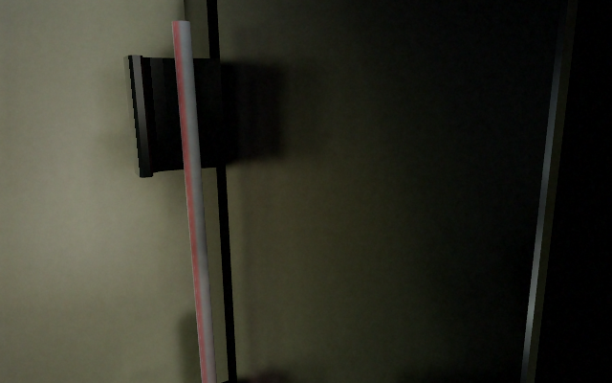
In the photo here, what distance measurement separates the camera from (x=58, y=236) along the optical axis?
0.172 meters

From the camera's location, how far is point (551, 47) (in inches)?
1.86

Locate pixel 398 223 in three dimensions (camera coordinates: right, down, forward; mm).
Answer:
(15, 5, 74)

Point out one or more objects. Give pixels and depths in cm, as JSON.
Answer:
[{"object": "pink-striped straw", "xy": [191, 152], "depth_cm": 14.8}]

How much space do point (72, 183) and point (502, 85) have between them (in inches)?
6.44

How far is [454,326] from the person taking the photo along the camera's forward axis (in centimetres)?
6.5

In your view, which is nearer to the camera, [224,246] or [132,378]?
[224,246]

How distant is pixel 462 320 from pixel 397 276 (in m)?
0.014

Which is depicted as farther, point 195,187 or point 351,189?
point 195,187

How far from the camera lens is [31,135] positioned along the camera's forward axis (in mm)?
161

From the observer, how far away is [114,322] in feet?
0.619

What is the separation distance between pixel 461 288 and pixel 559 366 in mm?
141

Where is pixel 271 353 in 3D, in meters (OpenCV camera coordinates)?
(-0.011, 0.049, 0.135)

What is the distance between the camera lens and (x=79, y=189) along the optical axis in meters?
0.172

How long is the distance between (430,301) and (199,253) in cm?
10.4

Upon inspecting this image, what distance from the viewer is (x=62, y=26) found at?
16.0 cm

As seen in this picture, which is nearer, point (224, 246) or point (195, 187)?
point (195, 187)

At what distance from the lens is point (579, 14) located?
0.149 meters
